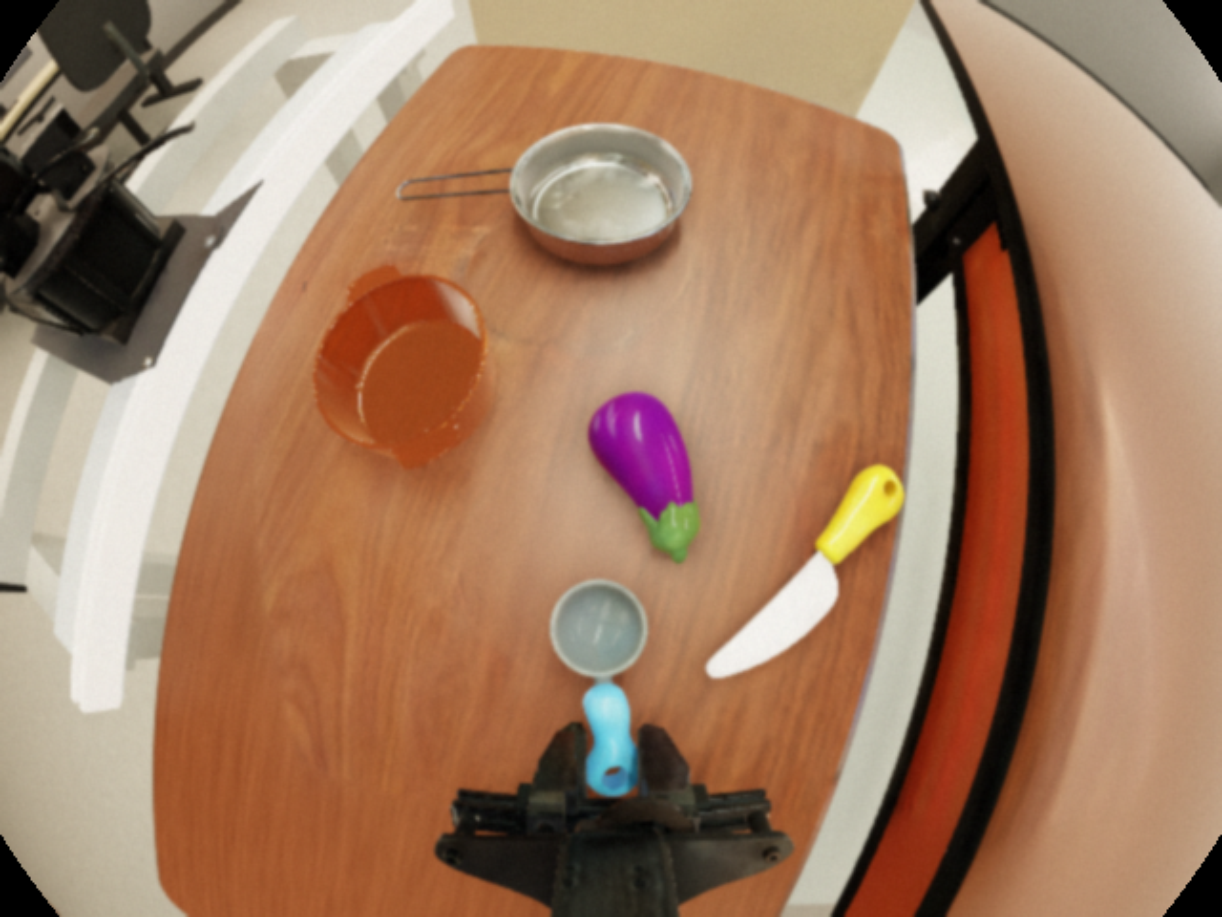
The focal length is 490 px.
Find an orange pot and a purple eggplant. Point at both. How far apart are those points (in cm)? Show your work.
Orange pot: pixel (434, 346), depth ≈ 24.0 cm
Purple eggplant: pixel (634, 421), depth ≈ 21.0 cm
Gap in the image plane ≈ 11.0 cm
Depth gap = 24.0 − 21.0 = 3.0 cm
Total distance = √(gap in the image plane² + depth gap²) = √(11.0² + 3.0²) = 11.4 cm
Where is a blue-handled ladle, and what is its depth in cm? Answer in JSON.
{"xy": [598, 629], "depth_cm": 19.1}
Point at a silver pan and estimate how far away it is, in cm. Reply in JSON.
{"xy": [600, 209], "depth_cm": 26.4}
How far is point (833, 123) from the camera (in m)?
0.296
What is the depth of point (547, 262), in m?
0.255
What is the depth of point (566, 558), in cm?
21.8
